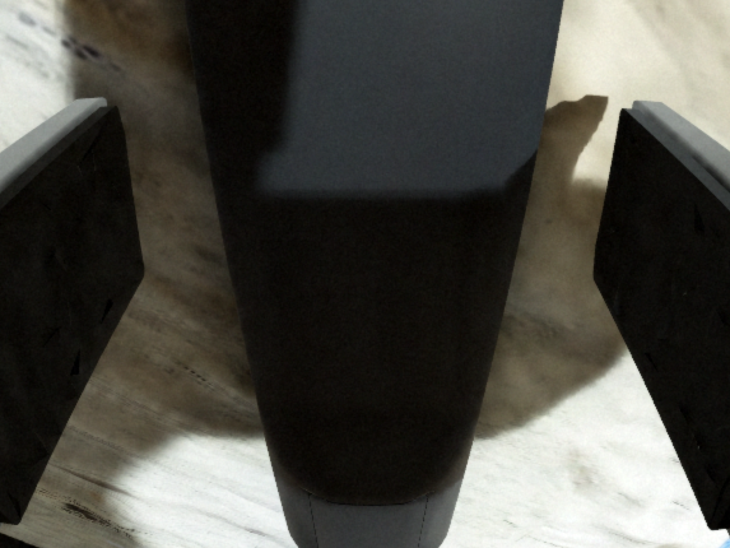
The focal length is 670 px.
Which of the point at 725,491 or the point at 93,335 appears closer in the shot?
the point at 725,491

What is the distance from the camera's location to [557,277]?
11.2cm

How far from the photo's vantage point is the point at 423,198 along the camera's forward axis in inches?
3.42

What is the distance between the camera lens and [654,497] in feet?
0.58

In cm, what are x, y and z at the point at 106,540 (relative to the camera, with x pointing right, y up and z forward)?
(-9.5, -9.8, 22.0)

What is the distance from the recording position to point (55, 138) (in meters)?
0.06

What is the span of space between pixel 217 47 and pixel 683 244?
55 mm

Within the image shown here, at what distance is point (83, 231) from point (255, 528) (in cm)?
15.8

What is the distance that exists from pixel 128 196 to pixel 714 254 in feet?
0.21

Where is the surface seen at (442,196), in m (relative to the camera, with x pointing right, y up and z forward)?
(0.010, 0.010, 0.087)

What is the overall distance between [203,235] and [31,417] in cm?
5.6

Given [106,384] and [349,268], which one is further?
[106,384]

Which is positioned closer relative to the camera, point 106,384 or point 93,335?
point 93,335

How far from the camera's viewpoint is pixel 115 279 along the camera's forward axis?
75mm

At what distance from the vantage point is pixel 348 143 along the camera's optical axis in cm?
8.1

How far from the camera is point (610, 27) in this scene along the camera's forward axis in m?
0.08

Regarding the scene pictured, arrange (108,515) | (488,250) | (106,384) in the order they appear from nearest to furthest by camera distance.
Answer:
(488,250) → (106,384) → (108,515)

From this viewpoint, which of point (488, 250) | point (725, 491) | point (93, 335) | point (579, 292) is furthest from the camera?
point (579, 292)

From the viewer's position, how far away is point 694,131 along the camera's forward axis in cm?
6.5

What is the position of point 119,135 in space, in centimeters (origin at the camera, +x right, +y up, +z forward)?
(-2.9, 1.6, 7.5)

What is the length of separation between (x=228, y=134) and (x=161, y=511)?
147 millimetres

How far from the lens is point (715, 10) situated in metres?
0.07

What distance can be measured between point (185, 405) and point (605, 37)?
11.5 cm
